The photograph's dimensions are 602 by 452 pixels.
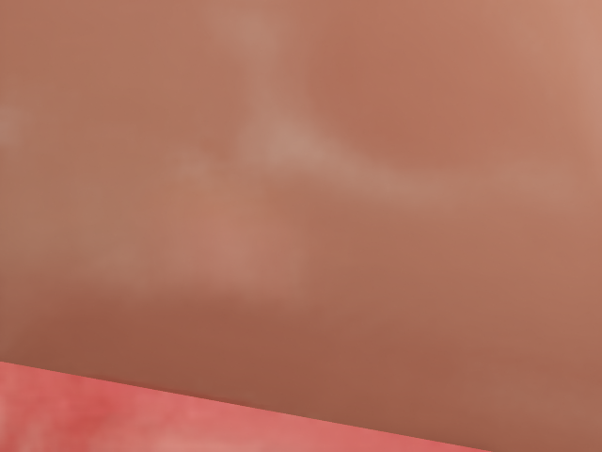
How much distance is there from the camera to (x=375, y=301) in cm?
2.7

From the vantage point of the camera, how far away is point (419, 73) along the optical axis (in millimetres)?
23

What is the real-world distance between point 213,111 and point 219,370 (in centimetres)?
1.4

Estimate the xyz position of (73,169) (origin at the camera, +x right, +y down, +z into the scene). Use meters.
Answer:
(-0.011, -0.003, 0.027)

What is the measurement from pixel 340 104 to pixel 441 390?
1.4cm

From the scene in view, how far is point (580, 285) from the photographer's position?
2.4 centimetres

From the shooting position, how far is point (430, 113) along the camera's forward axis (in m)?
0.023

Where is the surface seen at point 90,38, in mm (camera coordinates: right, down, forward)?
(-9, -8, 25)

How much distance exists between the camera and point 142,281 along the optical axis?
29 mm

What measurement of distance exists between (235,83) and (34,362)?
0.068 ft

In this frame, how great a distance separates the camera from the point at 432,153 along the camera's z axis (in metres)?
0.024

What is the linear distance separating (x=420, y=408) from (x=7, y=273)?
22mm

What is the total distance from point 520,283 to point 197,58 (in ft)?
0.054

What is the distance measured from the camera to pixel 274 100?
0.024 meters

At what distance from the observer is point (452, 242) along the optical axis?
0.081ft

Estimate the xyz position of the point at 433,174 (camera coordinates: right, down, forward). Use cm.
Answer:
(0.5, -0.2, 2.4)

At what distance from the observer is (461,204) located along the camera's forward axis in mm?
24
